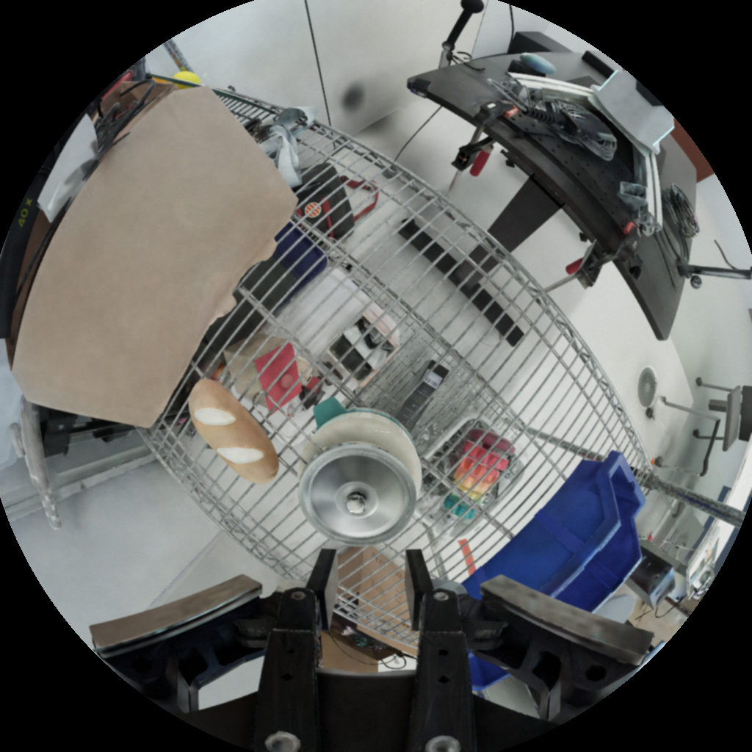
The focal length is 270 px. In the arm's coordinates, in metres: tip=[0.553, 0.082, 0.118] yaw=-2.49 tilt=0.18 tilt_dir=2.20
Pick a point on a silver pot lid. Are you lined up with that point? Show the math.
Silver pot lid: pixel (355, 490)
Where the gripper would land: (373, 486)
Error right in the picture ~ -0.015 m
Error up in the picture ~ -0.005 m
Picture right, in the arm's axes = (cos(yaw), sin(yaw)) = (cos(-2.49), sin(-2.49)) = (-0.795, -0.606)
Picture up, in the arm's axes = (-sin(yaw), cos(yaw)) = (0.606, -0.795)
Move = error right * picture right + error up * picture up = -0.015 * (-0.795, -0.606) + (-0.005) * (0.606, -0.795) = (0.009, 0.013) m
Target = tip + move = (0.553, 0.082) + (0.009, 0.013) = (0.562, 0.095) m
Distance to move = sqrt(0.009**2 + 0.013**2) = 0.016 m
Lined up (within 0.02 m)? 0.016 < 0.02, so yes
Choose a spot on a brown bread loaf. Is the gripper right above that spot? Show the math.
Brown bread loaf: pixel (213, 413)
Where the gripper would land: (373, 486)
Error right in the picture ~ -0.166 m
Error up in the picture ~ 0.048 m
Picture right, in the arm's axes = (cos(yaw), sin(yaw)) = (cos(-2.49), sin(-2.49)) = (-0.795, -0.606)
Picture up, in the arm's axes = (-sin(yaw), cos(yaw)) = (0.606, -0.795)
Move = error right * picture right + error up * picture up = -0.166 * (-0.795, -0.606) + 0.048 * (0.606, -0.795) = (0.161, 0.062) m
Target = tip + move = (0.553, 0.082) + (0.161, 0.062) = (0.714, 0.144) m
Distance to move = sqrt(0.161**2 + 0.062**2) = 0.173 m
Lined up (within 0.02 m)? 0.173 >= 0.02, so no
